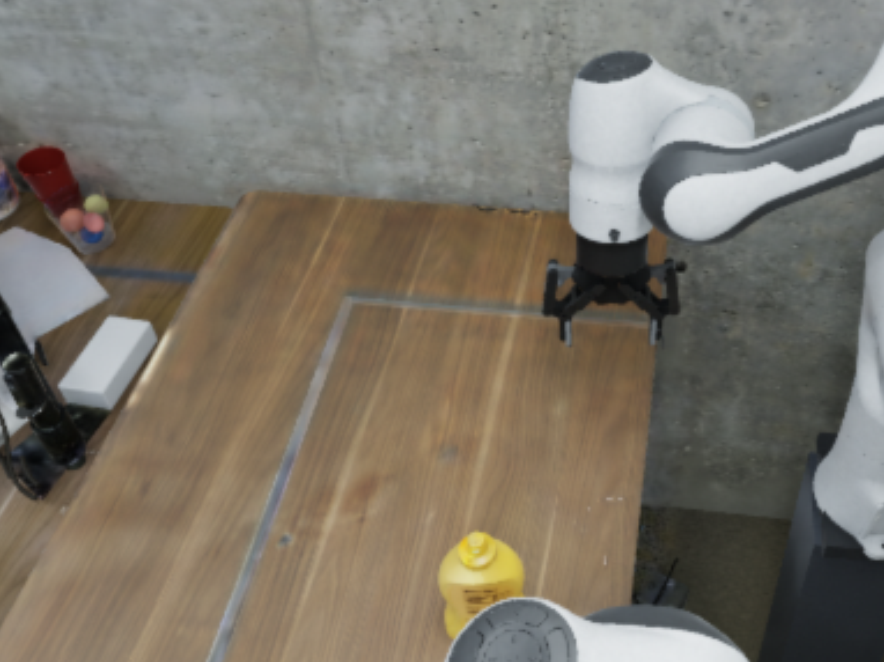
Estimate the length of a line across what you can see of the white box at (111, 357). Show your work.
True size ≈ 14.7 cm
Edge pixels: (80, 404), (137, 319)
Apparent size = √((137 − 80)² + (404 − 319)²) = 102 px
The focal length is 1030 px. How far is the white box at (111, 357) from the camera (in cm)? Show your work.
Depth = focal length × true size ÷ apparent size = 1030 × 14.7 ÷ 102 = 148.4 cm
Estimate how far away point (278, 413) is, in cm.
144.5
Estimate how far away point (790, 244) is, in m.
1.74
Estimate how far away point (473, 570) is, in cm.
109.8
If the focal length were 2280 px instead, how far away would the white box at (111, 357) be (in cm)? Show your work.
Depth = focal length × true size ÷ apparent size = 2280 × 14.7 ÷ 102 = 328.6 cm
